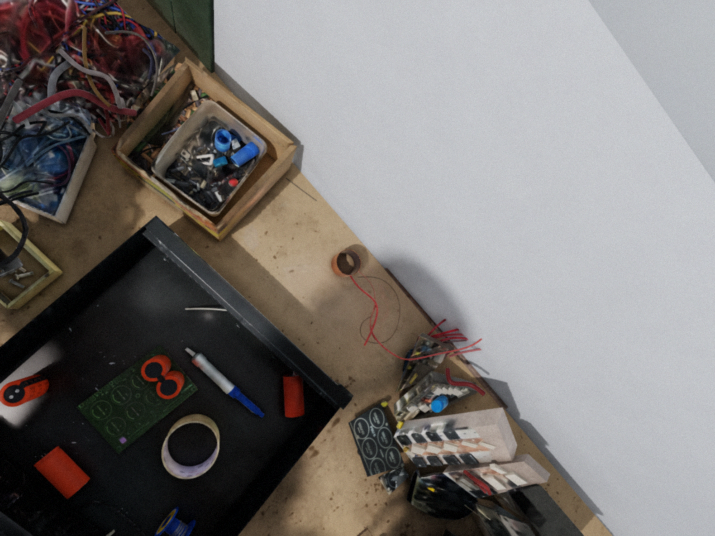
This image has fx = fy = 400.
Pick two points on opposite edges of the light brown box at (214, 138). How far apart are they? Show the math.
True span ~ 21.3 cm
Edge pixels: (166, 200), (244, 102)
Apparent span = sqrt((244 - 166)**2 + (200 - 102)**2) = 125 px
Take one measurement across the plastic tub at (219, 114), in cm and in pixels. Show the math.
True span ~ 13.7 cm
Edge pixels: (176, 131), (243, 183)
Apparent span = sqrt((243 - 176)**2 + (183 - 131)**2) = 85 px
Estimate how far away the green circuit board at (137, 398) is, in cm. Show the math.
True span ~ 10.2 cm
Edge pixels: (118, 375), (157, 422)
Apparent span = sqrt((157 - 118)**2 + (422 - 375)**2) = 61 px
Depth = focal length * true span / apparent span = 400 * 10.2 / 61 = 66.9 cm
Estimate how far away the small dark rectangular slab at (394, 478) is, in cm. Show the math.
True span ~ 5.3 cm
Edge pixels: (383, 486), (406, 471)
Apparent span = sqrt((406 - 383)**2 + (486 - 471)**2) = 27 px
Depth = focal length * true span / apparent span = 400 * 5.3 / 27 = 78.5 cm
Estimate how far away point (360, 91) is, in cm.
50.8
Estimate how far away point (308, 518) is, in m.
0.74
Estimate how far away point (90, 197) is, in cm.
68.9
